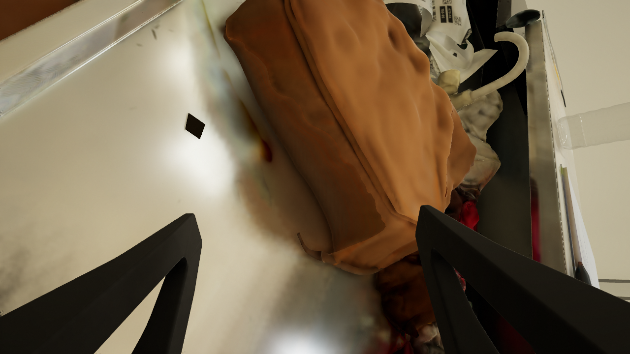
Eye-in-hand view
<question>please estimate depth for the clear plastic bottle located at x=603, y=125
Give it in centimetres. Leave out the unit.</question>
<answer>55.7</answer>
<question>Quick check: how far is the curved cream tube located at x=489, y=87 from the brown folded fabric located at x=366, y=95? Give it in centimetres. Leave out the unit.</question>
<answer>46.5</answer>
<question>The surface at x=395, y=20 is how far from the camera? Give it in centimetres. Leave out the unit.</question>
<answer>44.1</answer>
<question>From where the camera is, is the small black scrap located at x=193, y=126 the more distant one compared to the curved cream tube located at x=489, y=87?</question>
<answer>no</answer>
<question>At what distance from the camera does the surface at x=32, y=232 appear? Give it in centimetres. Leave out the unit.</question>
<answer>21.8</answer>
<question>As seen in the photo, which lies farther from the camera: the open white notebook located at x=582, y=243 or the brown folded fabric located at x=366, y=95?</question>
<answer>open white notebook</answer>
